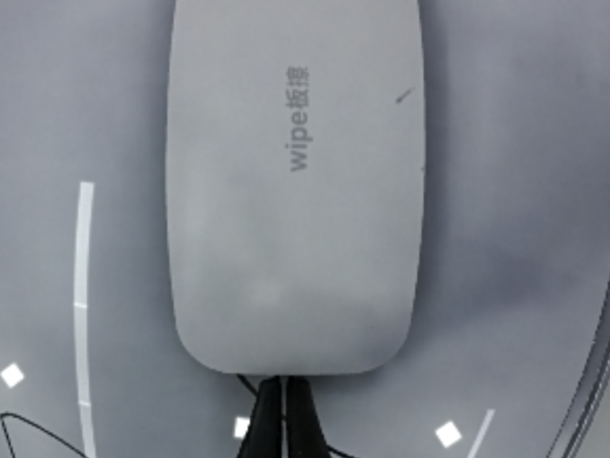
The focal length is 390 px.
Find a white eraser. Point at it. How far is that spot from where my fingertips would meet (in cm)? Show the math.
Where the fingertips would meet: pixel (287, 395), depth ≈ 10.7 cm
White eraser: pixel (270, 56), depth ≈ 8.0 cm
Forward = object depth - fingertip depth = 8.0 - 10.7 = -2.7 cm
Right of the fingertips ≈ -0.3 cm
Down from the fingertips ≈ -8.9 cm
Straight-line distance = √(forward² + right² + down²) = √((-2.7)² + (-0.3)² + (-8.9)²) = 9.3 cm
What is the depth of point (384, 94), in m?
0.082
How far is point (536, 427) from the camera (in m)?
0.125
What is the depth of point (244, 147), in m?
0.082
